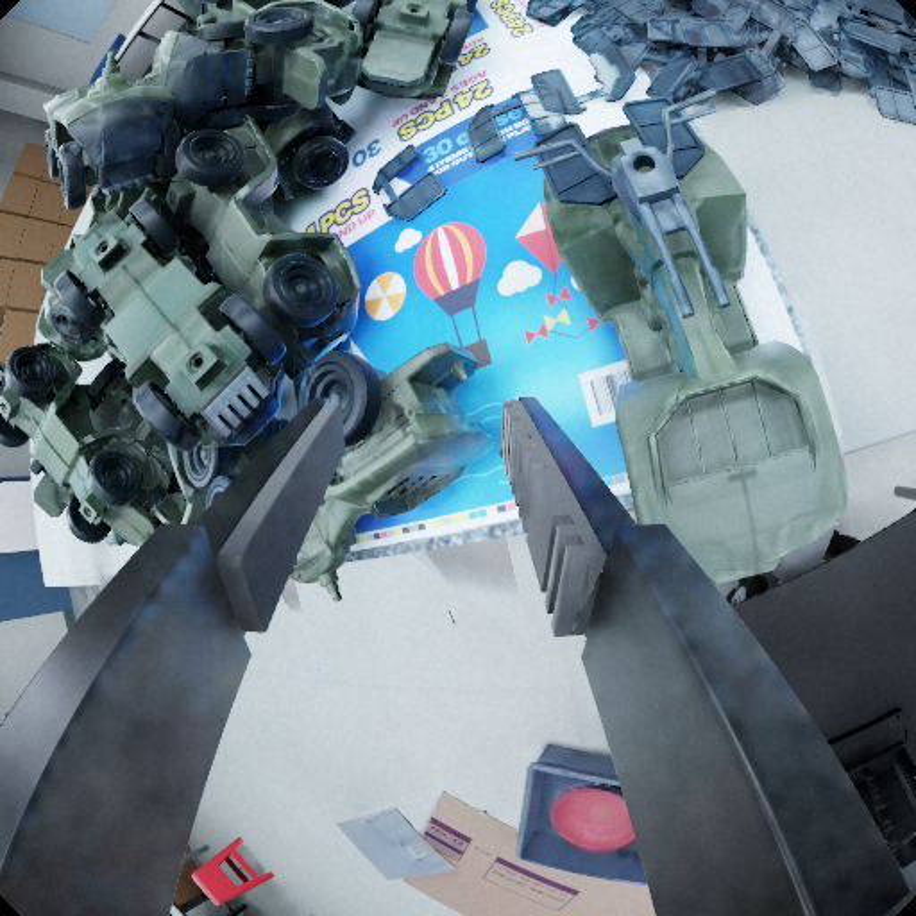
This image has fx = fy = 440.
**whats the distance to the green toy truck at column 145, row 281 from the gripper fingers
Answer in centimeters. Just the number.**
22.7

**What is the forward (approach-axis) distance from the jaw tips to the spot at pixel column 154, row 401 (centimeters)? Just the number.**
9.0

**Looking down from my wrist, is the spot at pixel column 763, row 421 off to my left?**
no

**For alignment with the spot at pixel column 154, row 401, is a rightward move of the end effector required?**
no

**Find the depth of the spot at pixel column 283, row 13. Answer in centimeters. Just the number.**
16.0

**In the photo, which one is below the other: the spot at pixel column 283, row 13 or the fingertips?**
the fingertips

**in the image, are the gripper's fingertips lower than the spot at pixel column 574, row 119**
yes

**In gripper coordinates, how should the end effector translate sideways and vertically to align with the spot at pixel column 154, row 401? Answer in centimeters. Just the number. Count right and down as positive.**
(-13.6, 1.6)

